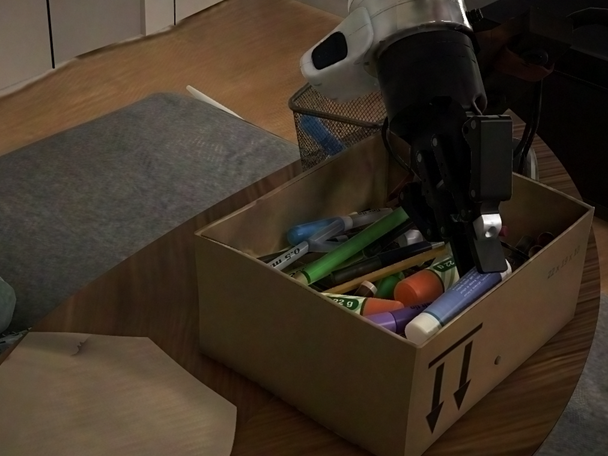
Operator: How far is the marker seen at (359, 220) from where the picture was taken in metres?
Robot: around 0.876 meters
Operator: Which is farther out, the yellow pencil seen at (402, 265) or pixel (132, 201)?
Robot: pixel (132, 201)
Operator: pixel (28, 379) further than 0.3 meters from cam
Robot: yes
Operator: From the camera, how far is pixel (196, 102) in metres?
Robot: around 2.208 meters
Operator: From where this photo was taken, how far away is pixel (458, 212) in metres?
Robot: around 0.758 meters
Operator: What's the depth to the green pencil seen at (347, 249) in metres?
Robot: around 0.806 meters
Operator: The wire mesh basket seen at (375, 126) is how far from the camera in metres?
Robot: around 0.901 meters
